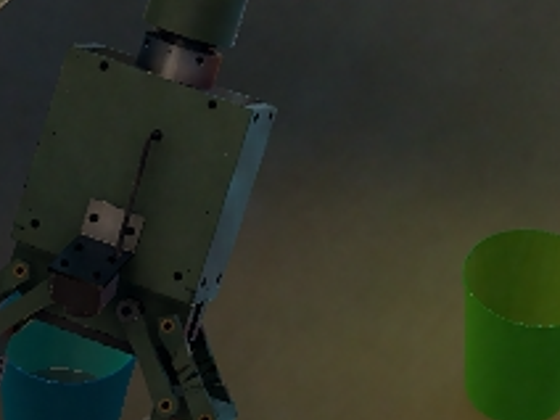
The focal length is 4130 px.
In camera coordinates, the green plastic cup @ [534, 294] has a depth of 7.3 feet.
The distance between the lens and the spot at pixel [344, 40] is 8.0 feet.
Comparing how far the spot at pixel [196, 194] and the spot at pixel [394, 416] are from the camera, the farther is the spot at pixel [394, 416].
The depth at the spot at pixel [262, 180] is 7.7 feet.
